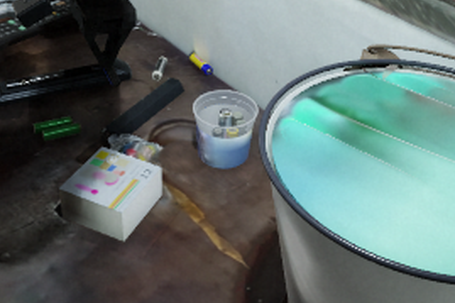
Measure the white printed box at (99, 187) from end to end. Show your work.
Actual span ≈ 9.6 cm
Edges: (71, 176), (150, 208)
Span in pixels = √((150 − 71)² + (208 − 176)²) = 85 px
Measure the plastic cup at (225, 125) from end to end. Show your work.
Actual span ≈ 10.3 cm
Edges: (225, 90), (225, 168)
Span in pixels = 168 − 90 = 78 px
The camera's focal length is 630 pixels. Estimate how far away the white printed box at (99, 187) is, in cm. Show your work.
Distance = focal length × actual span / span in pixels = 630 × 9.6 / 85 = 71.2 cm
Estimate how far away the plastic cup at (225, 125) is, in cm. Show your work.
Distance = focal length × actual span / span in pixels = 630 × 10.3 / 78 = 83.2 cm
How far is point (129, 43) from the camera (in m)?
1.054
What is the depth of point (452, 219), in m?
0.413
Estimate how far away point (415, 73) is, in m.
0.573
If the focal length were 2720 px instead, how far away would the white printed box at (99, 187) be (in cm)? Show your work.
Distance = focal length × actual span / span in pixels = 2720 × 9.6 / 85 = 307.2 cm
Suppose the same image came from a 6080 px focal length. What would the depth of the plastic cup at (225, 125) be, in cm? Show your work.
Distance = focal length × actual span / span in pixels = 6080 × 10.3 / 78 = 802.9 cm
